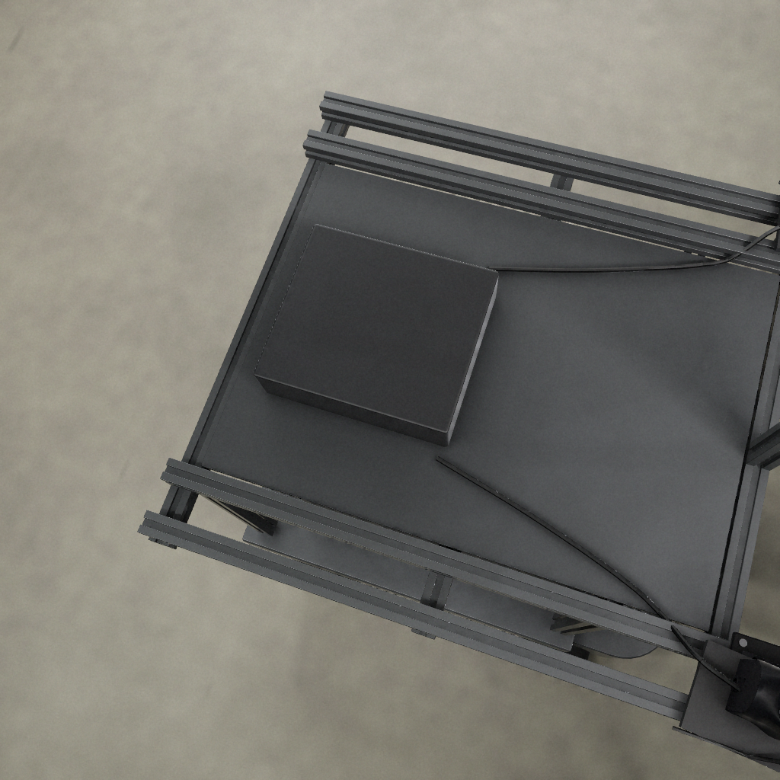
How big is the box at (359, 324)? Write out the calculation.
Real size ≈ 26.3 cm
Opposite edges: (282, 301), (475, 360)
Size in pixels = √((475 - 282)² + (360 - 301)²) = 202 px
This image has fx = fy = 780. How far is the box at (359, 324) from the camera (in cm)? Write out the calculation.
Distance from the camera = focal length · real size / size in pixels = 780 · 26.3 / 202 = 101.6 cm
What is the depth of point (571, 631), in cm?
126.3
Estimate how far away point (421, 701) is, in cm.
160.6
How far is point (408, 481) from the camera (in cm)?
100.5
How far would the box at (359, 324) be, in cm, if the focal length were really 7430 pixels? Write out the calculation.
Distance from the camera = focal length · real size / size in pixels = 7430 · 26.3 / 202 = 967.4 cm
